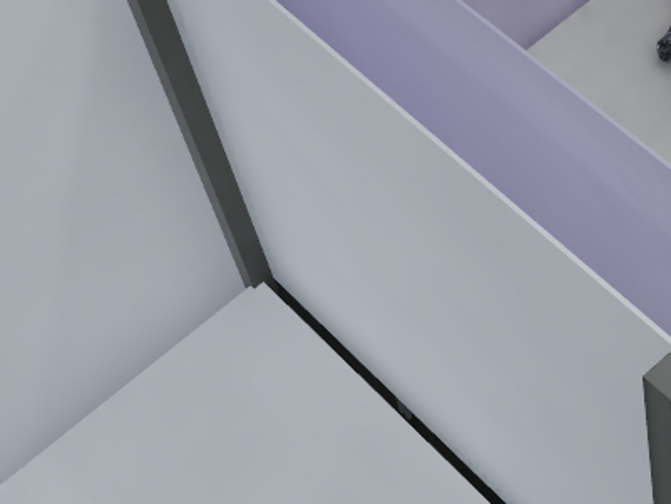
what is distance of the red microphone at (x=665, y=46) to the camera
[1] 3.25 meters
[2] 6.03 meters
1
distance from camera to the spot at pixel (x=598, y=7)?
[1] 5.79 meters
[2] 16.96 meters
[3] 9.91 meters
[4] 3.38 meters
4
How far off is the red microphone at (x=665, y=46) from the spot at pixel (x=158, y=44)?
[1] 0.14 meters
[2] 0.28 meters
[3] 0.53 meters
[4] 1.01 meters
4
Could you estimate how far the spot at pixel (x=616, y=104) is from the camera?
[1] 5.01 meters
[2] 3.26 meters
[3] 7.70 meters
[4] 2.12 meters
2
